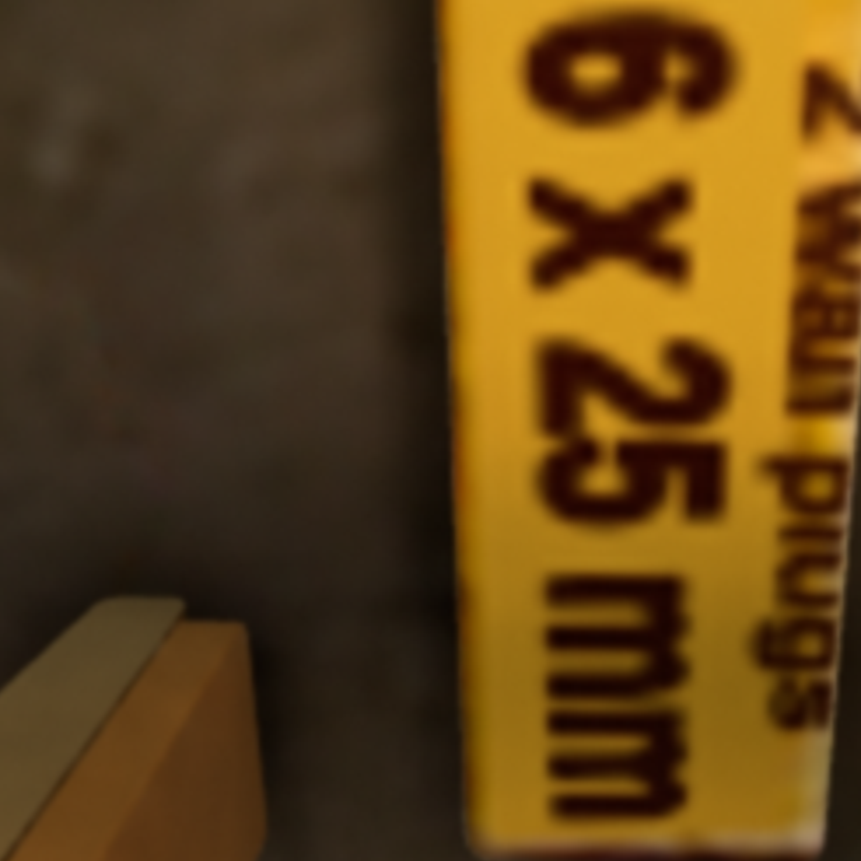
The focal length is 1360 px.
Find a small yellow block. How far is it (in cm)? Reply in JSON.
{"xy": [729, 239], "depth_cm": 5.4}
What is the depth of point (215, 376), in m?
0.07
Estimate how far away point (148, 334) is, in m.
0.06
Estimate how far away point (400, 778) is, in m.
0.07
